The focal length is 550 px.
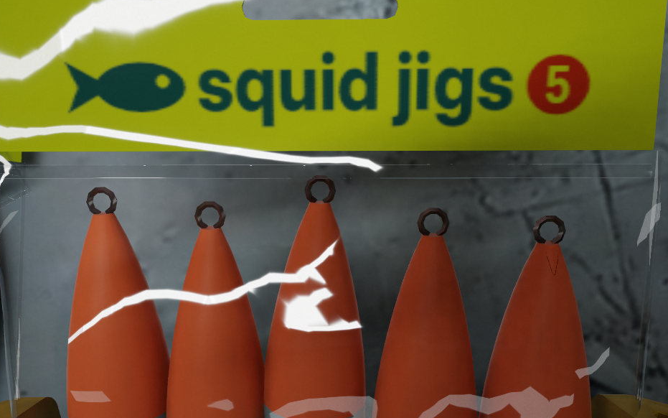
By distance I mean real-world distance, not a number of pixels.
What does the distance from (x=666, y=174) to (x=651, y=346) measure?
5.7cm

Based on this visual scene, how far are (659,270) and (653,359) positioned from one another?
31mm

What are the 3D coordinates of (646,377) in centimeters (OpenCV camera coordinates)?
(10.4, 5.6, 18.4)

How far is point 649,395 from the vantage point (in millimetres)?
185

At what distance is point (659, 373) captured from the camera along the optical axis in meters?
0.183

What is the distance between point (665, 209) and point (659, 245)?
0.012 metres

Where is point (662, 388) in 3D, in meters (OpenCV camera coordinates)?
(0.109, 0.060, 0.185)

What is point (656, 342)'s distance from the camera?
0.181m

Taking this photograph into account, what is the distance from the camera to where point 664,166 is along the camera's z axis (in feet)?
0.558

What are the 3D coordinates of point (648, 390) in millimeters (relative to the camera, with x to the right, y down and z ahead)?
(105, 60, 185)

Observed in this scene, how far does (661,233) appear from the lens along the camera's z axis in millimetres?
174

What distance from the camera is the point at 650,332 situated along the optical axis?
0.181 m

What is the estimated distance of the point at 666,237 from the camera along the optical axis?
0.174 metres

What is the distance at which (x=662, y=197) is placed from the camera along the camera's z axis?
17.2 cm

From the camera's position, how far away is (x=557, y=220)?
0.079m
